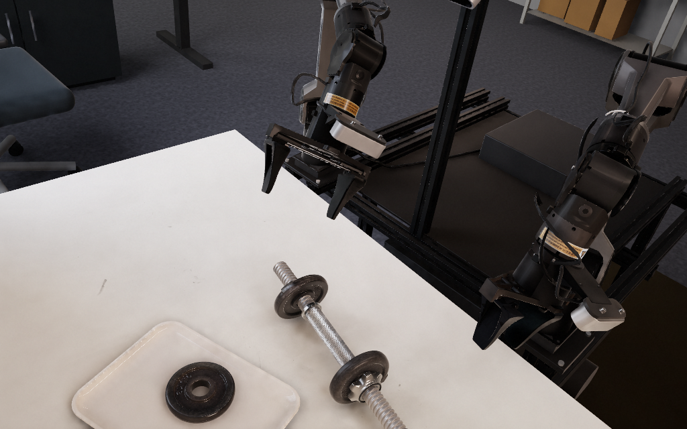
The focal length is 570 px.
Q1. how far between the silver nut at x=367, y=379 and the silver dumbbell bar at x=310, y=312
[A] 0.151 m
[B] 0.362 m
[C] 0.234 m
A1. [A]

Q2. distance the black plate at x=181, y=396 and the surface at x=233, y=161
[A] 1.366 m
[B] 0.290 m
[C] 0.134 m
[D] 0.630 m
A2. [D]

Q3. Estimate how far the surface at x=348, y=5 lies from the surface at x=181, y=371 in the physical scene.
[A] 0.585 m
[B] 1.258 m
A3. [A]

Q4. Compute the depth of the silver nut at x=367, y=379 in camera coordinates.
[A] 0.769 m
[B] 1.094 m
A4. [A]

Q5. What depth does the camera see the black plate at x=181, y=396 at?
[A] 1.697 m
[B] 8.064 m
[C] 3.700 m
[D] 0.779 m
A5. [D]

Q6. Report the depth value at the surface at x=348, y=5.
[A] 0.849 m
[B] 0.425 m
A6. [A]

